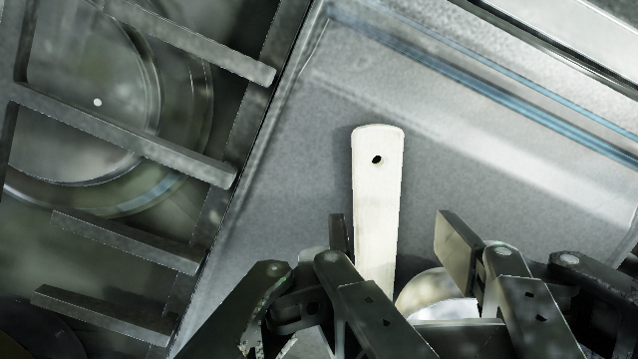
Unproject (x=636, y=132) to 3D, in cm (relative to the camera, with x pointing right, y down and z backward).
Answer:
(17.2, -2.6, -19.3)

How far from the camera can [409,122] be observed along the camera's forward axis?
19.3 cm

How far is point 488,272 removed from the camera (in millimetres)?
111

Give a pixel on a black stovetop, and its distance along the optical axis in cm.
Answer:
(253, 101), 20.2 cm

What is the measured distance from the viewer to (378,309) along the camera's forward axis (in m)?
0.088

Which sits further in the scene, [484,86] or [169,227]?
[169,227]

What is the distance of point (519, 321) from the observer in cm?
8.2

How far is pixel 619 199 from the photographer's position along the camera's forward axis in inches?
8.37

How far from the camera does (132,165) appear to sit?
23.2 cm

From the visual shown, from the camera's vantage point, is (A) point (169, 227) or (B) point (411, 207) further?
(A) point (169, 227)

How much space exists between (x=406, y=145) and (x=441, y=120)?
2.3 cm

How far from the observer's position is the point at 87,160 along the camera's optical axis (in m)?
0.222

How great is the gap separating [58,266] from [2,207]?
0.055m

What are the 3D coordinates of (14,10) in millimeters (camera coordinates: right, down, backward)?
(-142, -79, -167)

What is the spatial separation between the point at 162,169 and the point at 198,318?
100 mm

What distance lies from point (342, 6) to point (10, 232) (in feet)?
0.908

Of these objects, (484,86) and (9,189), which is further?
(9,189)

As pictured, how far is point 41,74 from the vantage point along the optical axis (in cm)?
20.6
